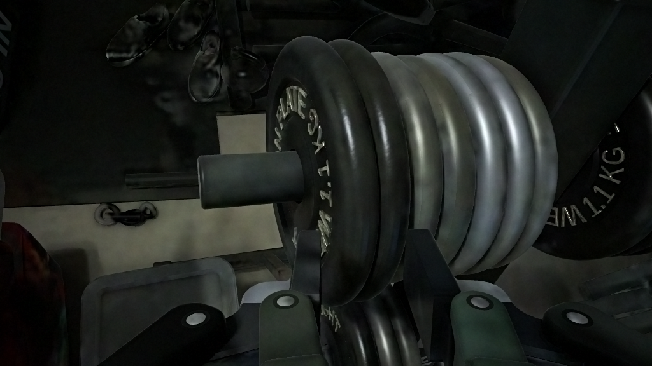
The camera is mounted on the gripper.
* **EE-frame vertical error the barbell plate @ 406,342 (cm; positive means down):** 16.0
* **Hand cam up/down from the gripper axis for pixel 354,157:** up
* **vertical gripper jog to pixel 329,288 in wrist frame (cm; use signs: + is down):** 3.4
* **approach-axis distance from the fingertips to the barbell plate @ 406,342 (cm):** 14.6
* **end effector advance needed to reach pixel 480,225 (cm):** 4.3
